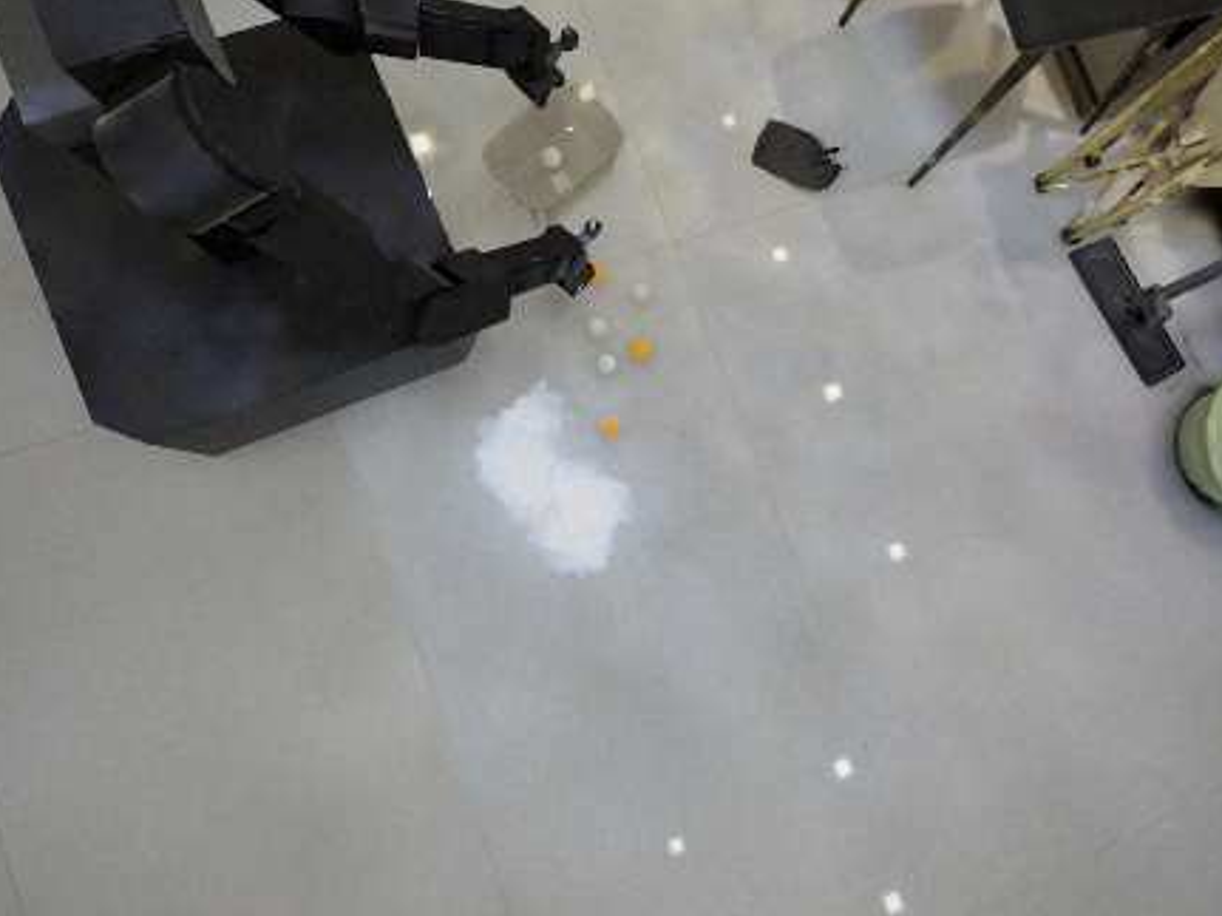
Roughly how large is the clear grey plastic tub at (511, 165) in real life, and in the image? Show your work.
Actual size ≈ 26.1 cm
Opposite edges: (504, 195), (605, 107)
Size in the image = sqrt((605 - 504)^2 + (195 - 107)^2) = 134 px
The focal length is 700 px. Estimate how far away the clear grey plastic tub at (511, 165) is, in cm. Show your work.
Distance from the camera = focal length * actual size / size in the image = 700 * 26.1 / 134 = 136.3 cm
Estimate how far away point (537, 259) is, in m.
1.13
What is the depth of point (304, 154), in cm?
115.8
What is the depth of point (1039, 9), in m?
1.08
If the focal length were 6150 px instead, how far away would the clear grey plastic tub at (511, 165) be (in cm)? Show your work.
Distance from the camera = focal length * actual size / size in the image = 6150 * 26.1 / 134 = 1197.9 cm
